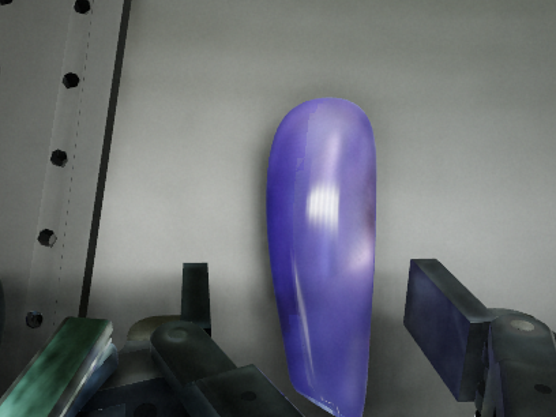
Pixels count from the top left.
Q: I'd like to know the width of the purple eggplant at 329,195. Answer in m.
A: My estimate is 0.030 m.
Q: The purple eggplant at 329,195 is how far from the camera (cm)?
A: It's 16.6 cm away.
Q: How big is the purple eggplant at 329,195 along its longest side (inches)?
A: About 3.5 in, I think.
